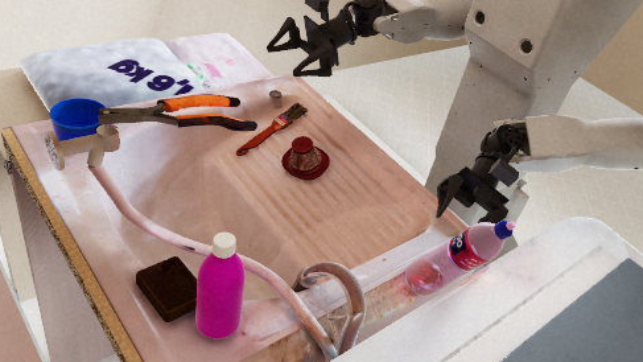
the magenta bottle seen at x=227, y=284 breadth	61 mm.
the pink plastic bottle seen at x=428, y=276 or the magenta bottle seen at x=227, y=284 in front	The magenta bottle.
the pale pink hose seen at x=139, y=218 camera range	844 mm.
